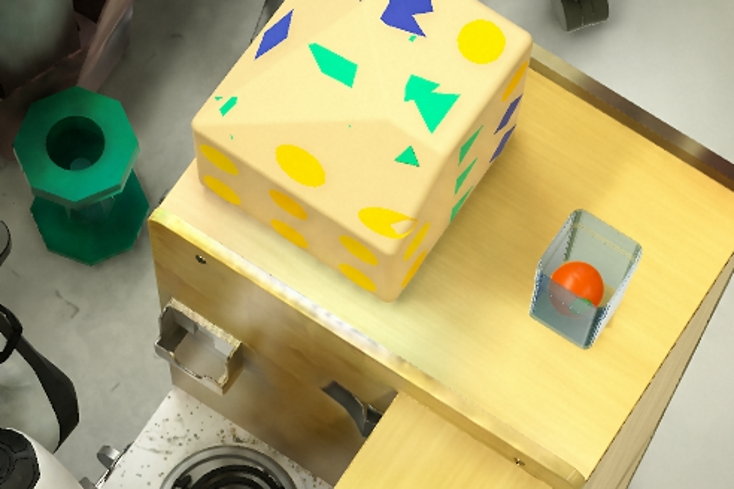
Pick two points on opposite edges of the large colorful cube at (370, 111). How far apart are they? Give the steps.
Actual size ≈ 20.0 cm
Edges: (255, 37), (478, 181)
Size in pixels = √((478 - 255)² + (181 - 37)²) = 265 px
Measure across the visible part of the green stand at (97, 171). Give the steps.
Actual size ≈ 11.7 cm
Edges: (30, 190), (135, 161)
Size in pixels = √((135 - 30)² + (190 - 161)²) = 109 px
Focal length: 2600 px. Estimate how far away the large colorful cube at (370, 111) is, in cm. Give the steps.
Distance = focal length · actual size / size in pixels = 2600 · 20.0 / 265 = 196.2 cm
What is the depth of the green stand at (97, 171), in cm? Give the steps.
Distance = focal length · actual size / size in pixels = 2600 · 11.7 / 109 = 279.1 cm
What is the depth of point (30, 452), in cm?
194.3
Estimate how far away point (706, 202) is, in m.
1.998
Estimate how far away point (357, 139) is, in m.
1.826
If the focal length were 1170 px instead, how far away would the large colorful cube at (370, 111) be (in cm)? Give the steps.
Distance = focal length · actual size / size in pixels = 1170 · 20.0 / 265 = 88.3 cm
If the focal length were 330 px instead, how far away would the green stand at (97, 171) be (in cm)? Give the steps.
Distance = focal length · actual size / size in pixels = 330 · 11.7 / 109 = 35.4 cm
